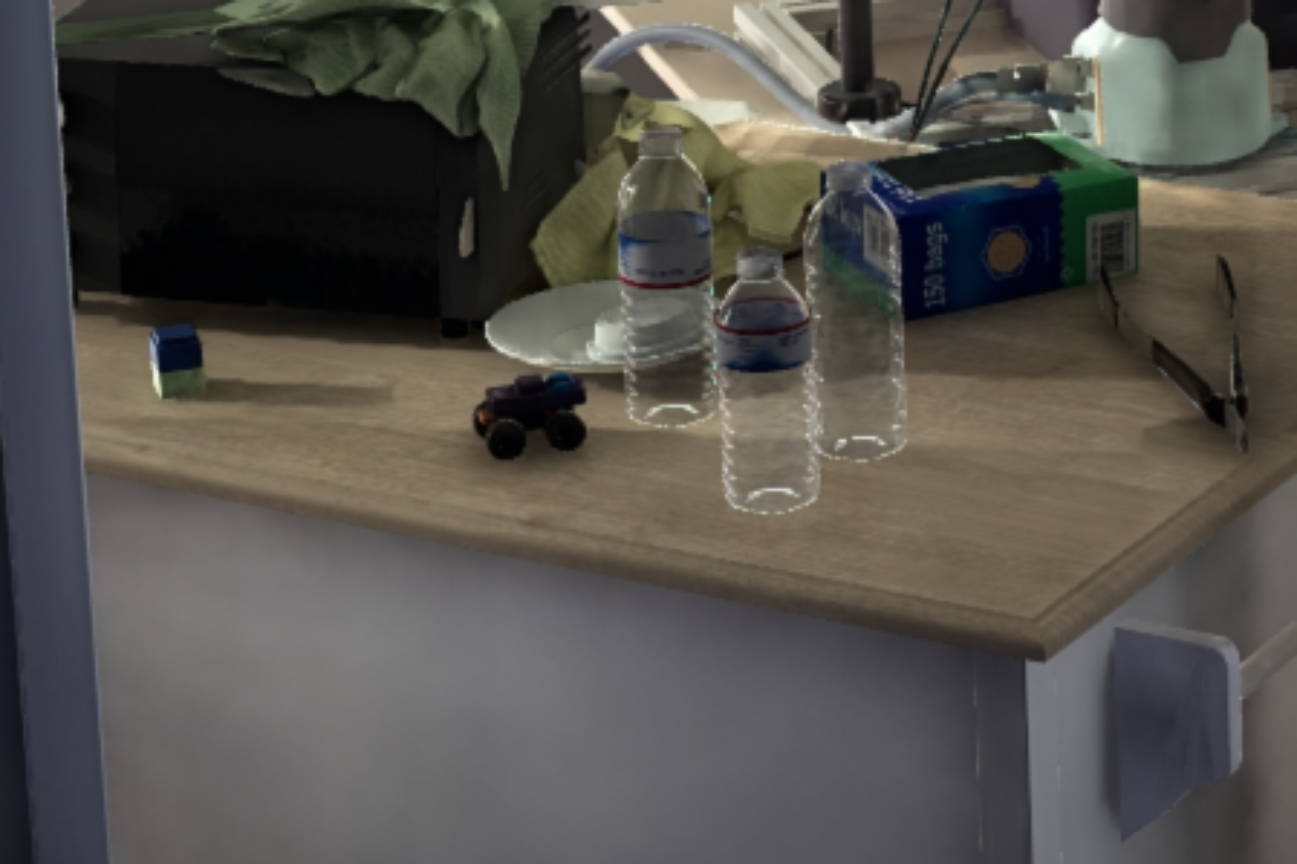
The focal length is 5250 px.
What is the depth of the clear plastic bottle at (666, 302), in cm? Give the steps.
True size ≈ 18.7 cm
Edges: (662, 156), (671, 427)
Size in pixels = √((671 − 662)² + (427 − 156)²) = 271 px
Distance from the camera = focal length × true size ÷ size in pixels = 5250 × 18.7 ÷ 271 = 362.3 cm
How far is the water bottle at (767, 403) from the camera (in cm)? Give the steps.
True size ≈ 15.6 cm
Edges: (759, 278), (775, 513)
Size in pixels = √((775 − 759)² + (513 − 278)²) = 236 px
Distance from the camera = focal length × true size ÷ size in pixels = 5250 × 15.6 ÷ 236 = 347.0 cm
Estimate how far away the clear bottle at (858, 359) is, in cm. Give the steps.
True size ≈ 18.3 cm
Edges: (847, 191), (865, 461)
Size in pixels = √((865 − 847)² + (461 − 191)²) = 271 px
Distance from the camera = focal length × true size ÷ size in pixels = 5250 × 18.3 ÷ 271 = 354.5 cm
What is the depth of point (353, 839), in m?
3.635
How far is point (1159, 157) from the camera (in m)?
4.238
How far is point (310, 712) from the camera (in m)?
3.617
